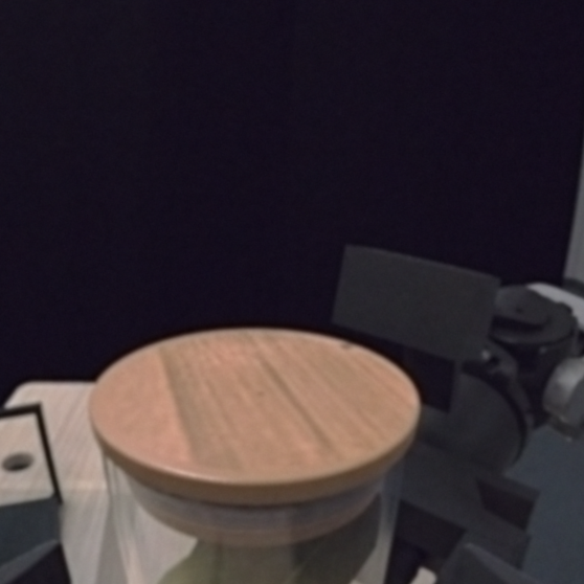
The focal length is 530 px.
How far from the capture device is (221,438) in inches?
3.42

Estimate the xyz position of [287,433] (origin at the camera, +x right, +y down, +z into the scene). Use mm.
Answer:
(-1, 24, 89)

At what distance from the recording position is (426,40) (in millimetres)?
1590

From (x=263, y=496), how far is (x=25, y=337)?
5.617 ft

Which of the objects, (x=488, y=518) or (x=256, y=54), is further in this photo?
(x=256, y=54)

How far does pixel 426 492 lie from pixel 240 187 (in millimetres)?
1513

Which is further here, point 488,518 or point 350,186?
point 350,186

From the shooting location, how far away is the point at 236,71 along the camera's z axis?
150.1 cm

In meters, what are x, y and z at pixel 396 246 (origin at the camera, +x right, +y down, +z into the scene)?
(0.351, -0.159, 1.777)

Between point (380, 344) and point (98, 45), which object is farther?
point (380, 344)

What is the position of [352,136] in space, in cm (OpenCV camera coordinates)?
(19.0, -50.3, 165.5)

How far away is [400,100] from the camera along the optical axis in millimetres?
1640

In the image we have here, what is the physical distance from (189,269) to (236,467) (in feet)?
5.13

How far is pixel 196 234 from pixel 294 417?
5.033 feet

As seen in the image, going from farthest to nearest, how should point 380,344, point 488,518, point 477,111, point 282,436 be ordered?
1. point 380,344
2. point 477,111
3. point 488,518
4. point 282,436

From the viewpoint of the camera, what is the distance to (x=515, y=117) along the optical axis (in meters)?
1.70

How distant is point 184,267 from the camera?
5.244 ft

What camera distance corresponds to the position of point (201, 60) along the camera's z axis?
144.5 cm

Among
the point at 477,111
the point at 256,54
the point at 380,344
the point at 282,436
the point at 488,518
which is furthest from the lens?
the point at 380,344

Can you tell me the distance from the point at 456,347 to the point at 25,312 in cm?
165.7

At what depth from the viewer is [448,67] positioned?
1.62 meters

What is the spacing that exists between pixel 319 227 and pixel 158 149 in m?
0.57

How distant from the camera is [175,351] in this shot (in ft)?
0.41
